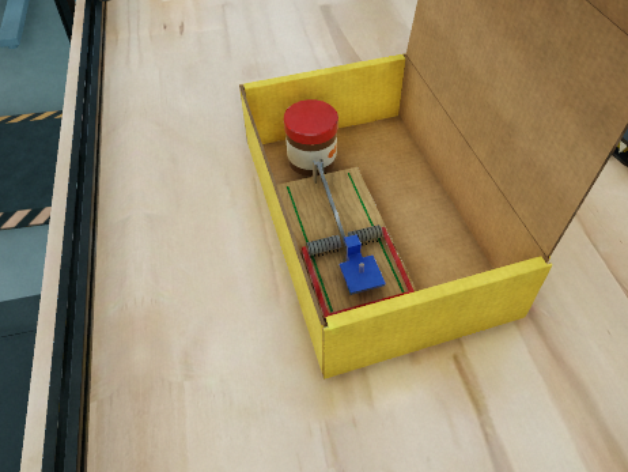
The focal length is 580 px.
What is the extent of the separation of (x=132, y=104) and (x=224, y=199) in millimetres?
166

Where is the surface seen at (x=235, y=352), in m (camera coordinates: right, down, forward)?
(-0.054, 0.080, 0.411)

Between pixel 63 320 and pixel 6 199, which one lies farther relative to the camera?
pixel 6 199

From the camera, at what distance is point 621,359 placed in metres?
0.401

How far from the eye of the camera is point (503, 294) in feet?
1.243

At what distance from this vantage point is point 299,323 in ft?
1.390

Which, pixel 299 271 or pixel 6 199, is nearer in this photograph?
pixel 299 271

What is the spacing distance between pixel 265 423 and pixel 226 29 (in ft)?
1.502

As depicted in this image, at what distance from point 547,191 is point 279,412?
0.221 m

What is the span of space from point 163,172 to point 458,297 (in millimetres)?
289

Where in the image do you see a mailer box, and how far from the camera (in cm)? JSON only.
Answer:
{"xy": [490, 173], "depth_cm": 41.2}

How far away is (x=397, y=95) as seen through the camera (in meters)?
0.534

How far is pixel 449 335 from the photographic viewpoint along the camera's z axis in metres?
0.403

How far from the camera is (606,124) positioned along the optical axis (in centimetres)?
29.4

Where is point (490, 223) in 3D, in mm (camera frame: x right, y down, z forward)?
(133, -9, 431)

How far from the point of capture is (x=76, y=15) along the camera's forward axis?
0.677 meters

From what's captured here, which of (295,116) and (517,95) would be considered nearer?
(517,95)

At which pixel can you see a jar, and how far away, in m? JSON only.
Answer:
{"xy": [309, 135], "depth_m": 0.465}

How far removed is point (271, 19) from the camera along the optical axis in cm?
66.8
